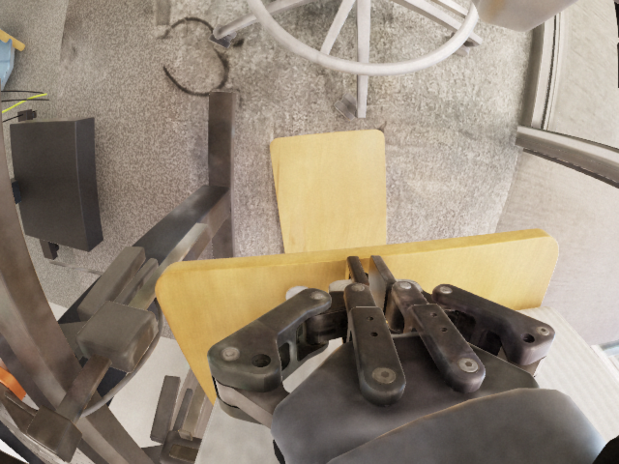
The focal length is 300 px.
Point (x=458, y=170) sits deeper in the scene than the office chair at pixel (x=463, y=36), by 37.5 centimetres.
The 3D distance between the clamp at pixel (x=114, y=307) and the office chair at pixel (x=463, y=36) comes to 70.5 centimetres.
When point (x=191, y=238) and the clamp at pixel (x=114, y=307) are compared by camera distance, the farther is point (x=191, y=238).
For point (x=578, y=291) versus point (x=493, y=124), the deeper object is point (x=578, y=291).
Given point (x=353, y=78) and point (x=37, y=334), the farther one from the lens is point (x=353, y=78).
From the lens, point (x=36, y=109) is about 71.6 centimetres away.
